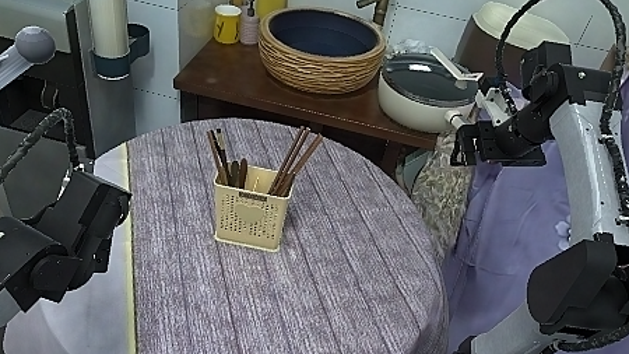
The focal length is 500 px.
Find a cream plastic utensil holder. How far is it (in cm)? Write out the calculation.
Location: (253, 181)
Opposite edges: (215, 199), (286, 214)
Apparent size = √((286 − 215)² + (214 − 199)²) = 73 px
Physical size ≈ 13.8 cm
Distance from the camera = focal length × physical size ÷ apparent size = 500 × 13.8 ÷ 73 = 94.5 cm
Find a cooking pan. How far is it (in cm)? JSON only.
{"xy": [411, 116], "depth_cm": 140.0}
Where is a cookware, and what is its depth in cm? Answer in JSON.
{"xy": [418, 81], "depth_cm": 140.1}
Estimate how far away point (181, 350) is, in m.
0.835
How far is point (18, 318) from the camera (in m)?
0.943
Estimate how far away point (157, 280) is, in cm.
93.5
